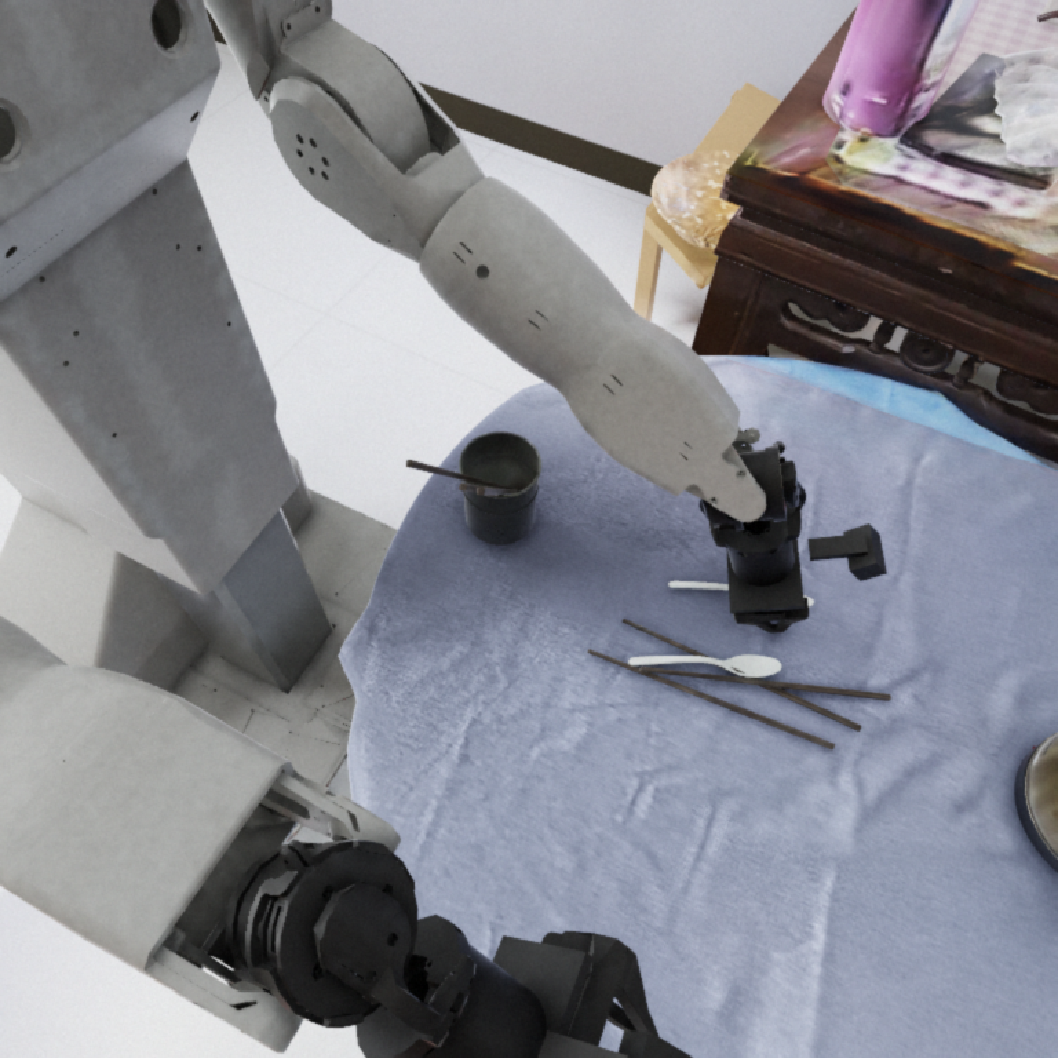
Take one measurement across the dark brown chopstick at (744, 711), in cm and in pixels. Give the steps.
Physical span: about 24.8 cm
Opposite edges: (588, 650), (834, 747)
Apparent span = sqrt((834 - 588)^2 + (747 - 650)^2) = 264 px
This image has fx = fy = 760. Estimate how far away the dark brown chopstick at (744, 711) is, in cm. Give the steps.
Depth = focal length * physical span / apparent span = 760 * 24.8 / 264 = 71.4 cm
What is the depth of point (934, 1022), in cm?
61.0
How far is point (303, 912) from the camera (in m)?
0.295
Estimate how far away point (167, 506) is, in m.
0.666
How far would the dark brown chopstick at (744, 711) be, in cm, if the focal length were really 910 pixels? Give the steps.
Depth = focal length * physical span / apparent span = 910 * 24.8 / 264 = 85.5 cm
